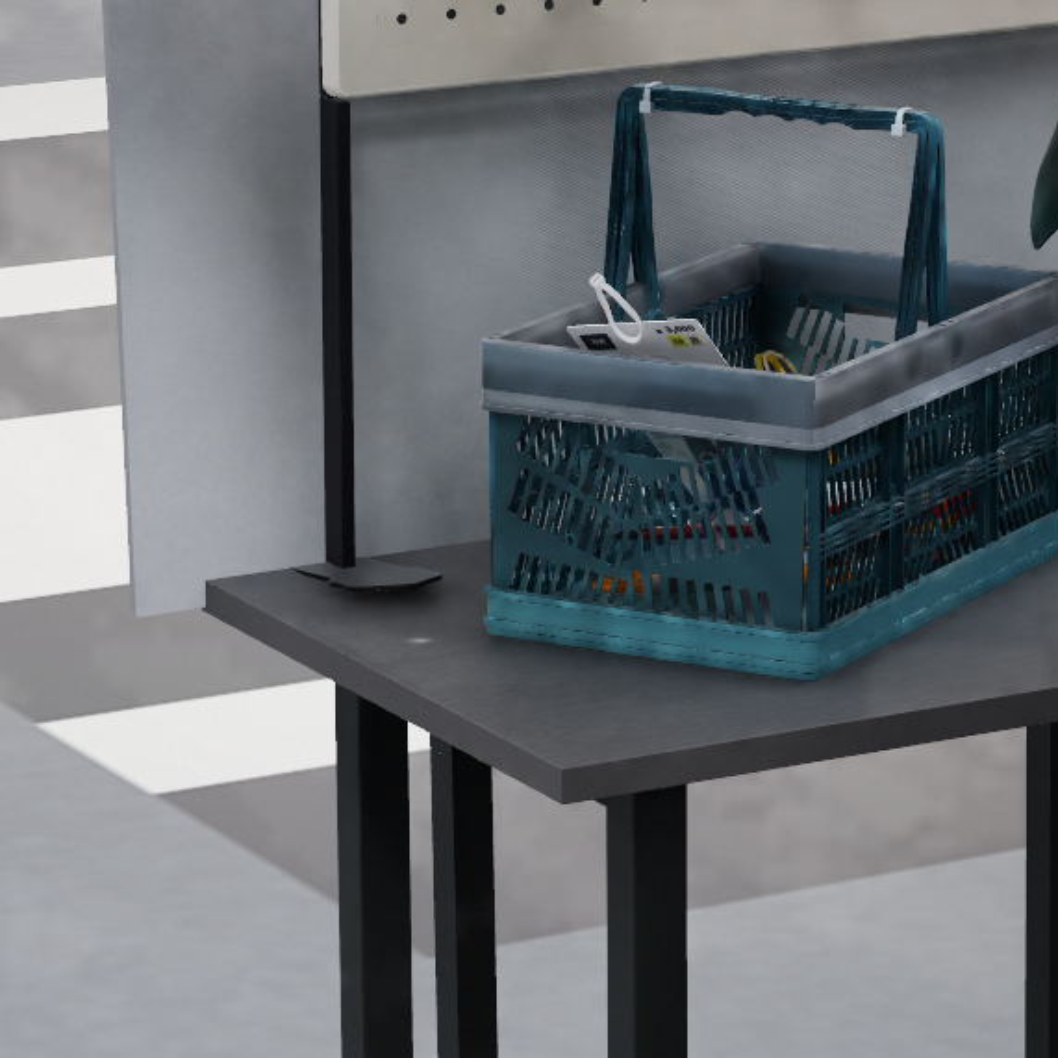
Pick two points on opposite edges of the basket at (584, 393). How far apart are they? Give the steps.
Physical span ≈ 30.4 cm
Opposite edges: (750, 672), (809, 100)
Span in the image = sqrt((809 - 750)^2 + (672 - 100)^2) = 575 px
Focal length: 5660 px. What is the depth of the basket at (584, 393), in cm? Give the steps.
Distance from the camera = focal length * physical span / span in the image = 5660 * 30.4 / 575 = 299.2 cm
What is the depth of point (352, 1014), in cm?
303.8
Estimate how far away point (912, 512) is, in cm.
289.4
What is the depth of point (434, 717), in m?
2.788
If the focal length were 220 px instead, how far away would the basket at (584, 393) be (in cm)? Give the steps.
Distance from the camera = focal length * physical span / span in the image = 220 * 30.4 / 575 = 11.6 cm
